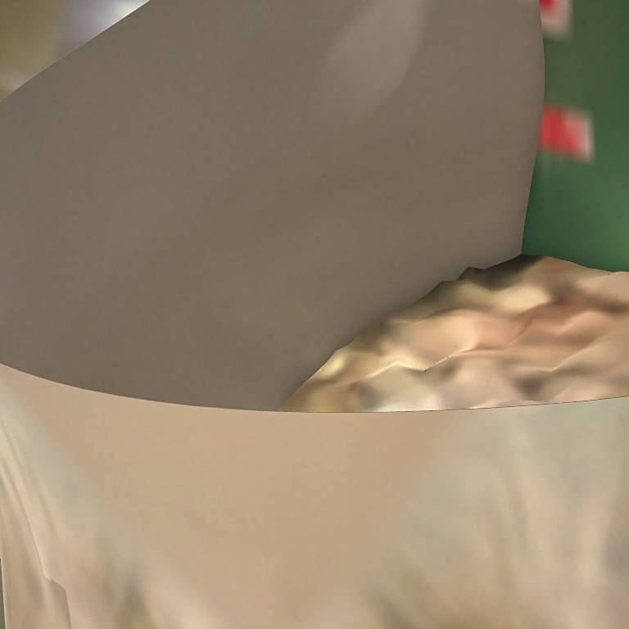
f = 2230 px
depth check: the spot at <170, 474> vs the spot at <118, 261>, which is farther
From the camera's viewpoint, the farther of the spot at <170, 474> and the spot at <118, 261> is the spot at <118, 261>.
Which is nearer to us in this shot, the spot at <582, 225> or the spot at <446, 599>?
Out of the spot at <582, 225> and the spot at <446, 599>, closest to the camera is the spot at <446, 599>.
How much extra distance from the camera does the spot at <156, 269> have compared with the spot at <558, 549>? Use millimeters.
Along the optical axis, the spot at <156, 269> is offset behind the spot at <558, 549> by 170 millimetres.
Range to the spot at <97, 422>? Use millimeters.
The z-distance from the camera to the spot at <97, 422> is 343 millimetres.
